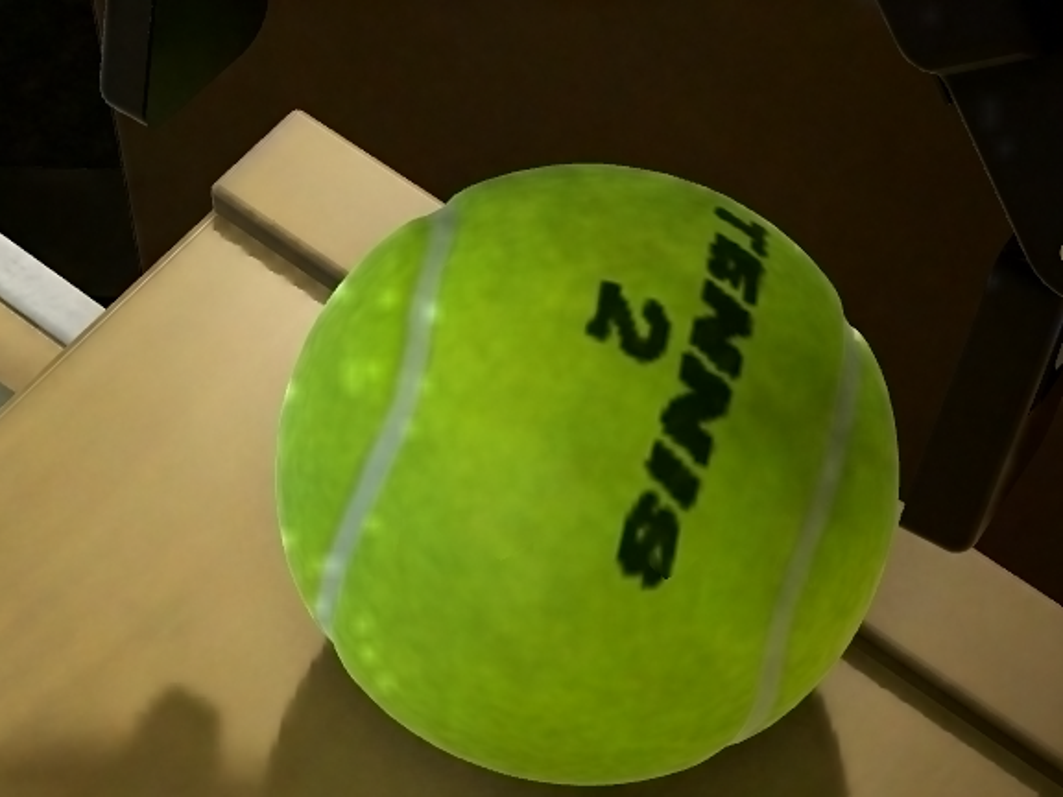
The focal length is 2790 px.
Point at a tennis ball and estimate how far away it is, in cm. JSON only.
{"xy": [624, 480], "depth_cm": 26.9}
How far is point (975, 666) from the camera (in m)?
0.320
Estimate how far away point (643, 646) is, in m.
0.273
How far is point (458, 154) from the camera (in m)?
0.563
